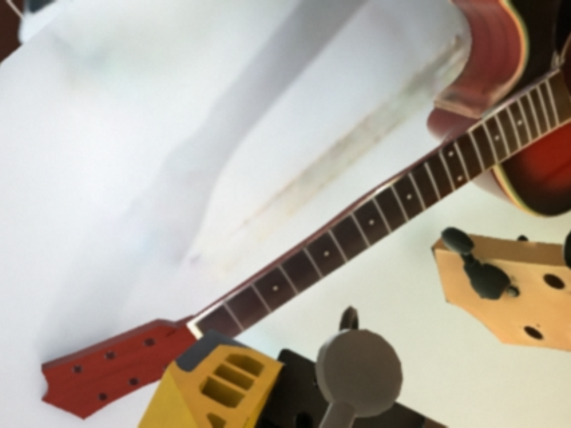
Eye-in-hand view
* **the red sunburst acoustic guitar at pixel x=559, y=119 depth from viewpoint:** 67.6cm
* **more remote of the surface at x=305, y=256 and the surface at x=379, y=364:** The surface at x=305, y=256
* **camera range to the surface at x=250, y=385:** 18.2cm
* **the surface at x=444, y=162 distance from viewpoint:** 65.3cm
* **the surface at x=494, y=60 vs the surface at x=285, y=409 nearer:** The surface at x=285, y=409
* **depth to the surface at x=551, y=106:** 66.9cm
